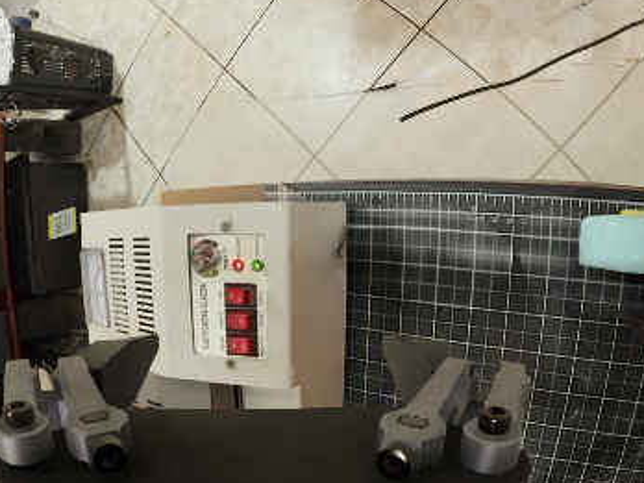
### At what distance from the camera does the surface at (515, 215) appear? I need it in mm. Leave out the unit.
275

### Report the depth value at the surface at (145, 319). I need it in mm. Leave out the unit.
295

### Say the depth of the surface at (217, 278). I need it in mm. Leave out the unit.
278

